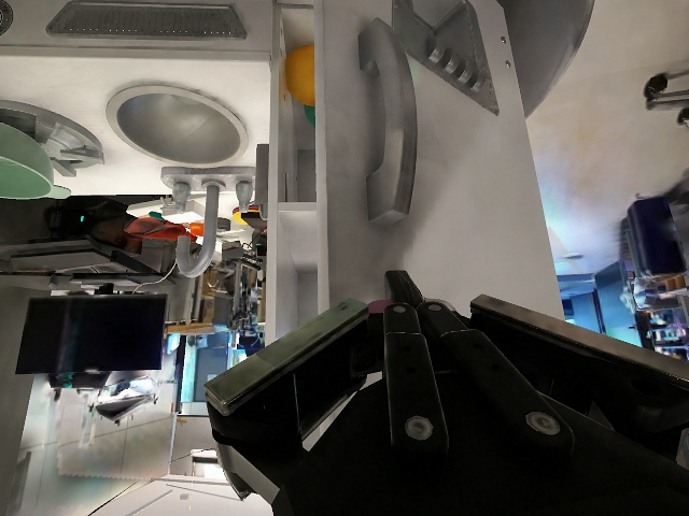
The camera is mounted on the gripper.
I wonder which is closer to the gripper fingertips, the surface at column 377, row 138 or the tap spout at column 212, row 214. the surface at column 377, row 138
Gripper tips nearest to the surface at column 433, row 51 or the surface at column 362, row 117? the surface at column 362, row 117
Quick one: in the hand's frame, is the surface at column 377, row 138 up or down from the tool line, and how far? up by 0.069 m
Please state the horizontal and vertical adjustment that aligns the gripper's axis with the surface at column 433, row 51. right by 0.045 m / up by 0.128 m
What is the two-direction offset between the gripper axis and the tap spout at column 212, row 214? left by 0.220 m / down by 0.051 m
